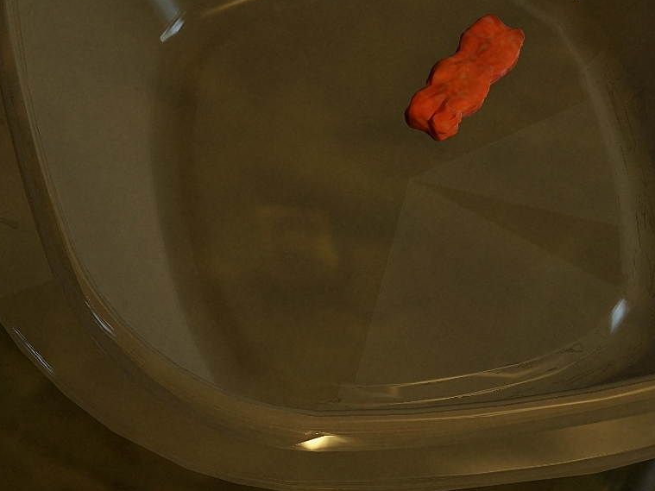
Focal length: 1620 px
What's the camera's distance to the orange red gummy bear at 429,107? 32.7 centimetres or so.
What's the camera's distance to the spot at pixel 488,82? 33.1 centimetres or so.
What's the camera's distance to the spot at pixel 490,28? 33.4 centimetres or so.
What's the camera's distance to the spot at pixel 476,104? 33.0 centimetres or so.
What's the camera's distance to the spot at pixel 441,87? 32.9 centimetres or so.
